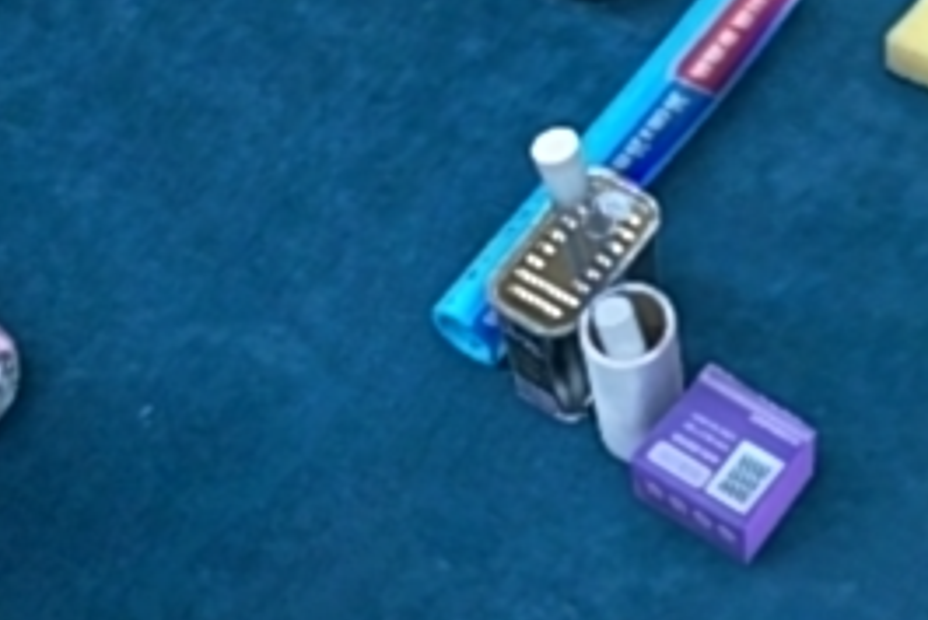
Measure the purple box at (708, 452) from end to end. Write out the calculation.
Actual size ~ 7.7 cm
Edges: (660, 420), (787, 505)
Apparent size = sqrt((787 - 660)**2 + (505 - 420)**2) = 153 px
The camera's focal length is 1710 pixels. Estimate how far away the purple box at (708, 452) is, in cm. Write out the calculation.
Depth = focal length * actual size / apparent size = 1710 * 7.7 / 153 = 86.1 cm
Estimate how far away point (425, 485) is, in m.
0.909
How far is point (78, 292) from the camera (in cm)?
100.3
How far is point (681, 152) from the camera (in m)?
0.981
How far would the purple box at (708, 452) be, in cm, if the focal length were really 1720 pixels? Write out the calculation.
Depth = focal length * actual size / apparent size = 1720 * 7.7 / 153 = 86.6 cm
